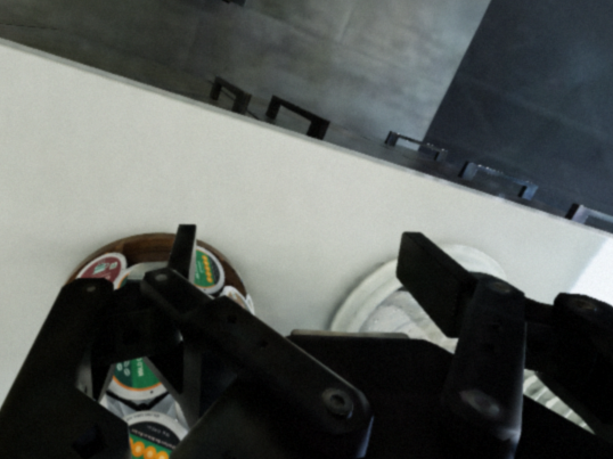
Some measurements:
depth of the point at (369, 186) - 405 millimetres.
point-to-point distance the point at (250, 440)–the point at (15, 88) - 308 millimetres.
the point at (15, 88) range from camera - 229 millimetres.
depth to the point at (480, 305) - 111 millimetres.
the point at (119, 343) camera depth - 98 millimetres.
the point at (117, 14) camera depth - 860 millimetres.
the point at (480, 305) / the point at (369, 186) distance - 303 millimetres.
